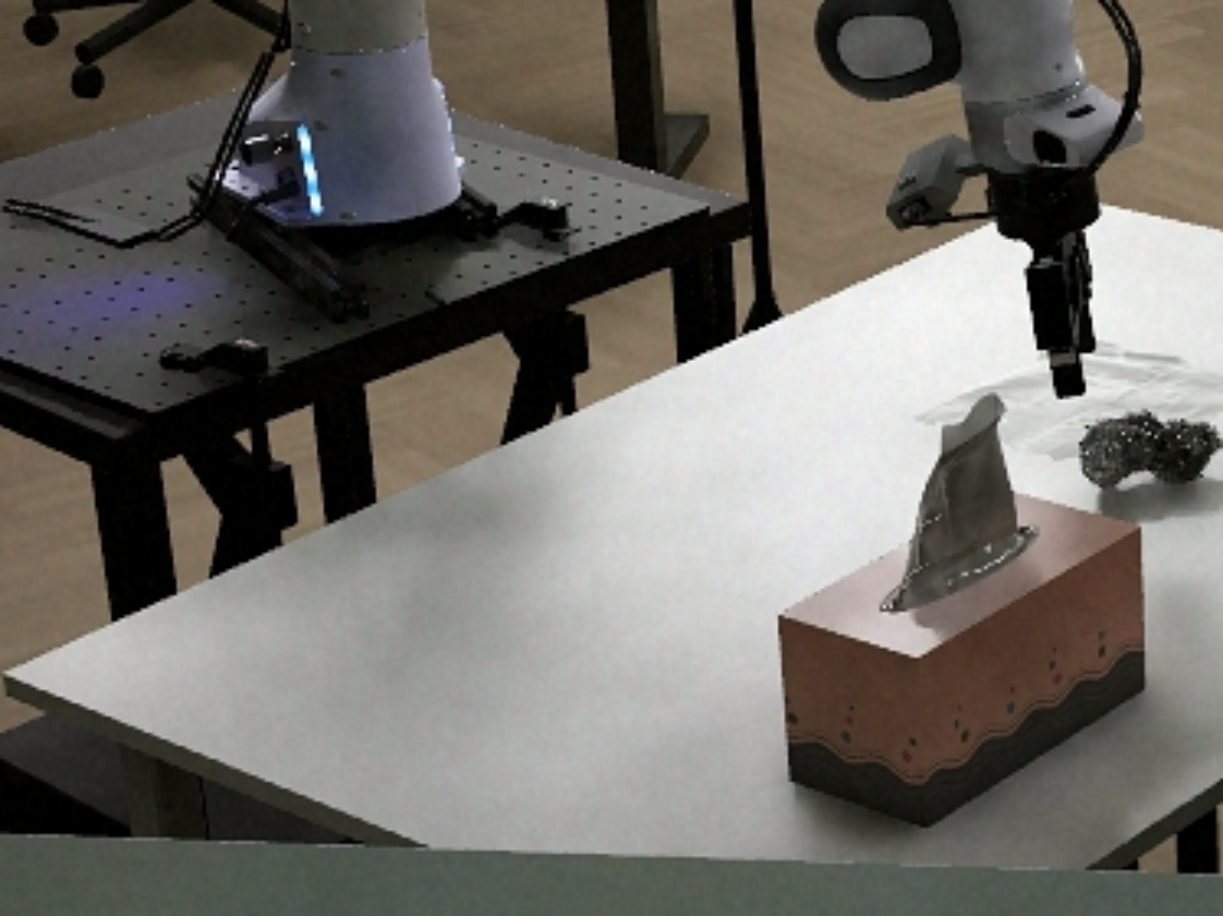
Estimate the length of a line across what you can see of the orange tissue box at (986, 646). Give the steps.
Actual size ≈ 27.0 cm
Opposite edges: (788, 756), (1140, 562)
Apparent size = √((1140 - 788)² + (756 - 562)²) = 402 px
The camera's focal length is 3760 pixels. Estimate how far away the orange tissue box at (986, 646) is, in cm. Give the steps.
Depth = focal length × actual size / apparent size = 3760 × 27.0 / 402 = 252.5 cm
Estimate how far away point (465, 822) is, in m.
2.414
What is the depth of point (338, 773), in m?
2.485
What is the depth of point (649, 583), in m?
2.733
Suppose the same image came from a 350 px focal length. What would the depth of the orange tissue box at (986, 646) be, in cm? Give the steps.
Depth = focal length × actual size / apparent size = 350 × 27.0 / 402 = 23.5 cm
